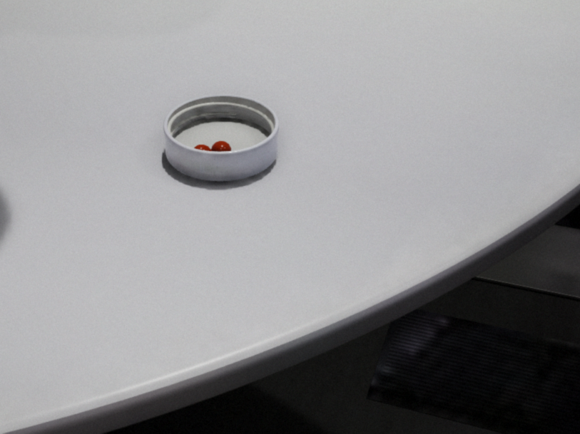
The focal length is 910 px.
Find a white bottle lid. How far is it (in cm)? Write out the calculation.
Location: (255, 146)
Edge pixels: (164, 137), (278, 137)
Span in the image = 278 - 164 = 114 px
Physical span ~ 3.8 cm
Depth = focal length * physical span / span in the image = 910 * 3.8 / 114 = 30.3 cm
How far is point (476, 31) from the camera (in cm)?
39.5
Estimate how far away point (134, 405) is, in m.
0.227
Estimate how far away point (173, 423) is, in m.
1.538
